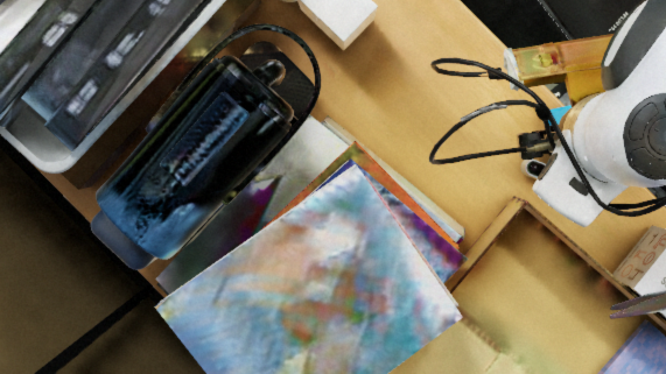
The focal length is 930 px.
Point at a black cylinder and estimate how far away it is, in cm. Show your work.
Pixel: (169, 206)
Opposite edges: (163, 104), (248, 184)
Apparent size = √((248 - 163)² + (184 - 104)²) = 117 px
Real size ≈ 11.8 cm
Distance = focal length × real size / apparent size = 930 × 11.8 / 117 = 93.8 cm
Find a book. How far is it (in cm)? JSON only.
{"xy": [316, 311], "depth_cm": 88.0}
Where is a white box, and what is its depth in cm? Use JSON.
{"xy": [665, 262], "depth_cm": 104.1}
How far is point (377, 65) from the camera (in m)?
1.131
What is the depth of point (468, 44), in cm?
113.6
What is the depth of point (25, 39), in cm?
92.9
